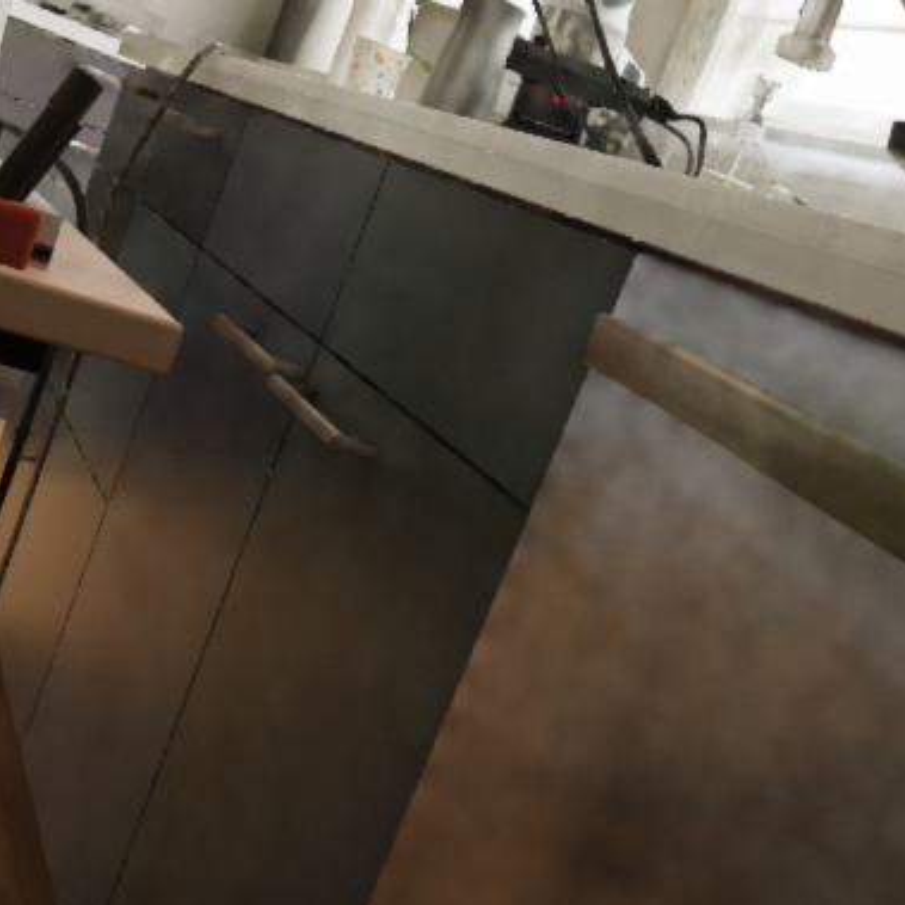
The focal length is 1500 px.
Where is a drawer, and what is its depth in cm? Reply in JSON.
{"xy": [168, 185], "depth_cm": 179.4}
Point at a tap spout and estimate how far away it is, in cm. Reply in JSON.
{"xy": [820, 22], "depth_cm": 127.0}
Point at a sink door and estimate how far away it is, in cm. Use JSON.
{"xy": [220, 423], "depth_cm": 136.9}
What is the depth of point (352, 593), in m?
1.018
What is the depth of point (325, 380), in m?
1.168
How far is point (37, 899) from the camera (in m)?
1.614
